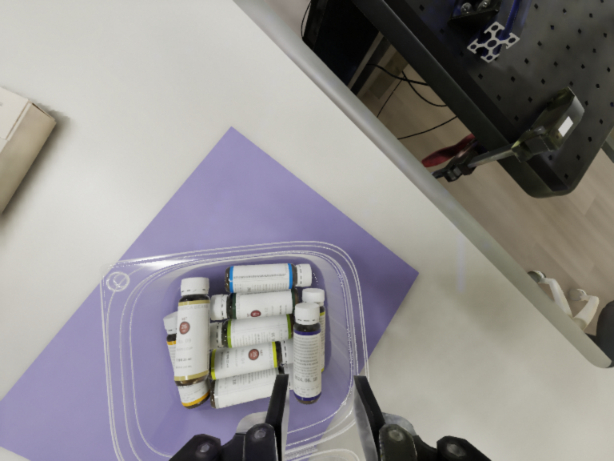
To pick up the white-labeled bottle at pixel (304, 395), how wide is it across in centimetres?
2.3 cm.
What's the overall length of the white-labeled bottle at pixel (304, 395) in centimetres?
6.3 cm.
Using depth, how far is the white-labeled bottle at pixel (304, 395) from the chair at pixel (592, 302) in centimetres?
166.9 cm.
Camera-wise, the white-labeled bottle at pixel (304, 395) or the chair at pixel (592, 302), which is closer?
The white-labeled bottle.
